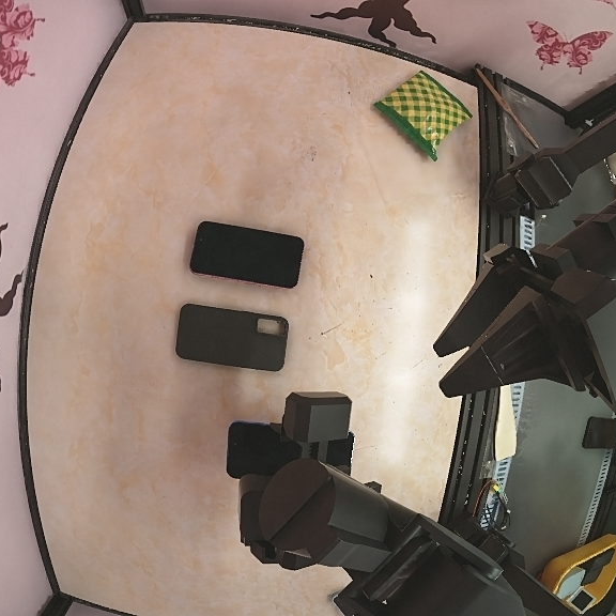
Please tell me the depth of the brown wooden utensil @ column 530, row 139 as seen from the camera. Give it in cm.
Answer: Looking through the camera, the brown wooden utensil @ column 530, row 139 is about 59.4 centimetres away.
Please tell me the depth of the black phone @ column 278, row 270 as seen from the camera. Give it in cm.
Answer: Looking through the camera, the black phone @ column 278, row 270 is about 44.1 centimetres away.
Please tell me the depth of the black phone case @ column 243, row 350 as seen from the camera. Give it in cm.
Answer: Looking through the camera, the black phone case @ column 243, row 350 is about 43.9 centimetres away.
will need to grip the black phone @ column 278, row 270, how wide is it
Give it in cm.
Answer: The span of the black phone @ column 278, row 270 from edge to edge is 7.1 centimetres.
